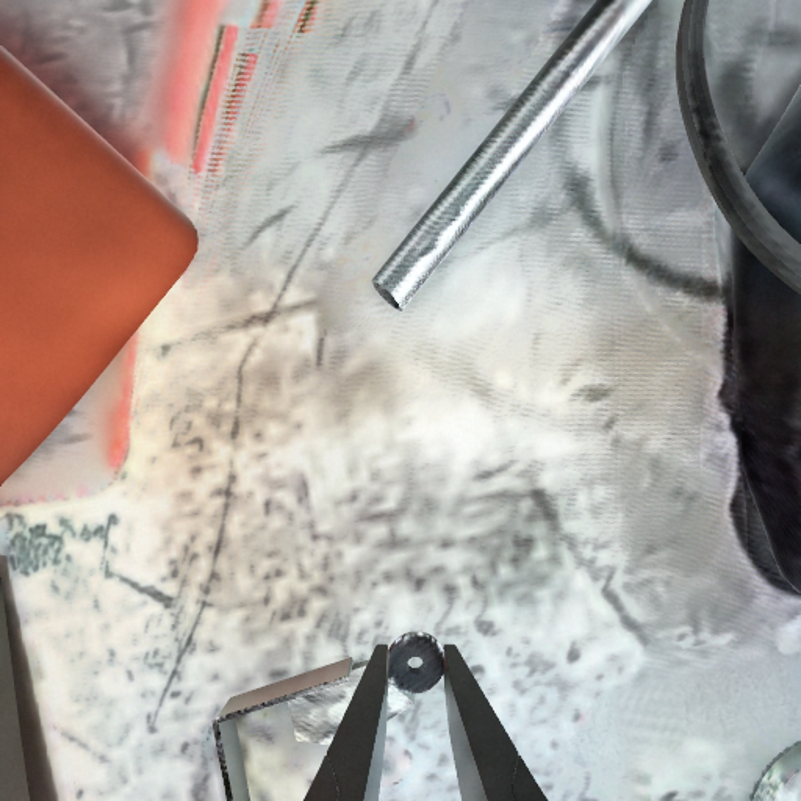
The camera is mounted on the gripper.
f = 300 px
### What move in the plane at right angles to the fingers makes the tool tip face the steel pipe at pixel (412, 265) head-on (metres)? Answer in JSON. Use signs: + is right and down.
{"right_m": 0.002, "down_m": -0.143}

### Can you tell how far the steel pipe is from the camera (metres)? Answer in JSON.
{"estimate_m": 0.143}

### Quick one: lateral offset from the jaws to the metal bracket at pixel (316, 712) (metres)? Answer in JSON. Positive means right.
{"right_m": -0.046}

